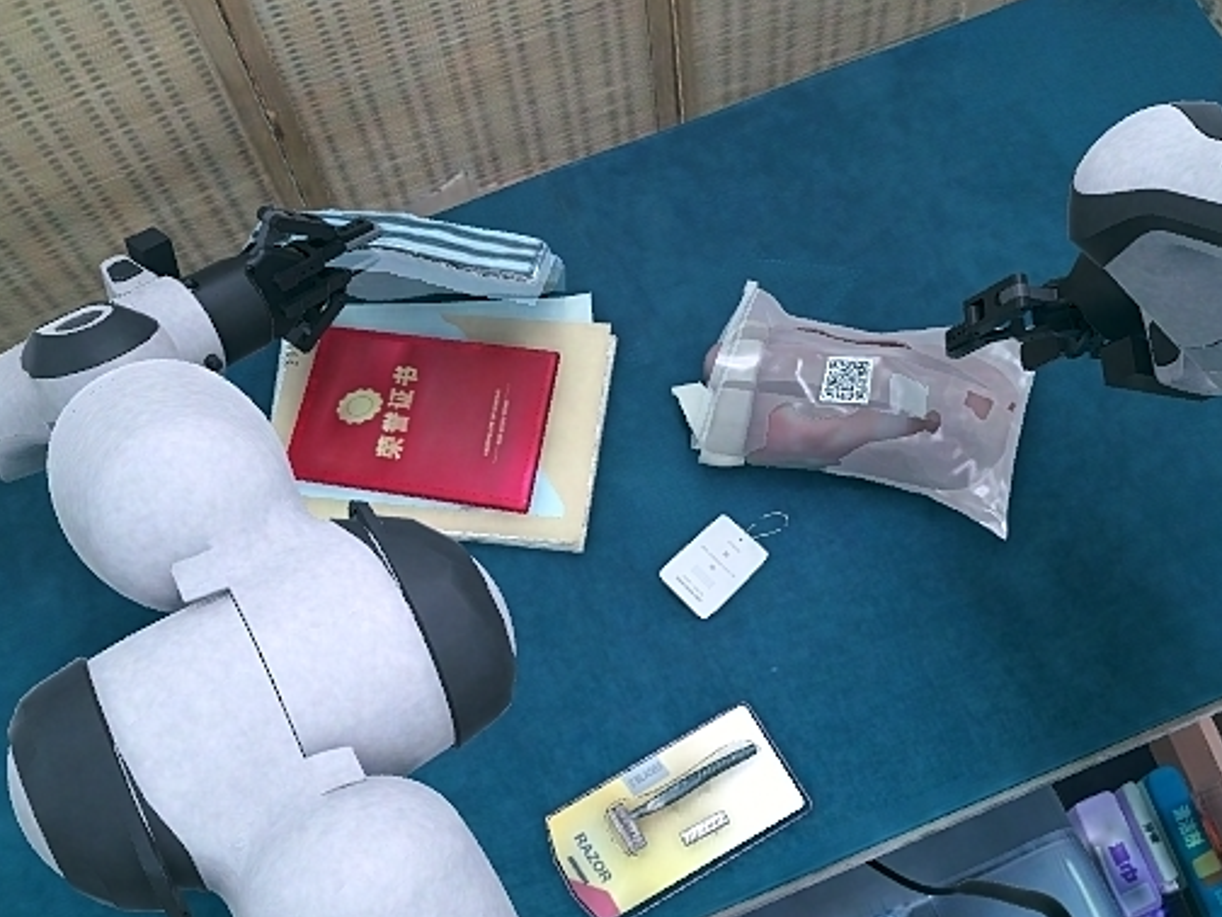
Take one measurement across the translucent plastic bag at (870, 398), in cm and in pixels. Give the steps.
Physical size ≈ 26.2 cm
Opposite edges: (717, 356), (1018, 440)
Size in pixels = √((1018 − 717)² + (440 − 356)²) = 313 px
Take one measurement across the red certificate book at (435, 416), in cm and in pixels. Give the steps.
Physical size ≈ 22.4 cm
Opposite edges: (303, 397), (545, 433)
Size in pixels = √((545 − 303)² + (433 − 397)²) = 245 px
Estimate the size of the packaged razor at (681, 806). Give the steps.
Physical size ≈ 18.9 cm
Opposite edges: (562, 877), (773, 753)
Size in pixels = √((773 − 562)² + (877 − 753)²) = 245 px
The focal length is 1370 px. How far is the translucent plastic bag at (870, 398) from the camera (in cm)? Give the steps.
Depth = focal length × physical size ÷ size in pixels = 1370 × 26.2 ÷ 313 = 114.7 cm
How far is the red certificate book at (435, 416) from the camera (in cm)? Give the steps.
Depth = focal length × physical size ÷ size in pixels = 1370 × 22.4 ÷ 245 = 125.3 cm
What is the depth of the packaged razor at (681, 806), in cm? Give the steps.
Depth = focal length × physical size ÷ size in pixels = 1370 × 18.9 ÷ 245 = 105.7 cm
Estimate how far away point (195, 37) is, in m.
1.462
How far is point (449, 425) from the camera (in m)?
1.211
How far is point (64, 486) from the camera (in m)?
0.619
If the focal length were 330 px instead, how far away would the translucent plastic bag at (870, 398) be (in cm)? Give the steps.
Depth = focal length × physical size ÷ size in pixels = 330 × 26.2 ÷ 313 = 27.6 cm
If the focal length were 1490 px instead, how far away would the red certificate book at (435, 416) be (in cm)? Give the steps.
Depth = focal length × physical size ÷ size in pixels = 1490 × 22.4 ÷ 245 = 136.2 cm
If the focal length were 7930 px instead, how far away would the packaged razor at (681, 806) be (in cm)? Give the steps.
Depth = focal length × physical size ÷ size in pixels = 7930 × 18.9 ÷ 245 = 611.7 cm
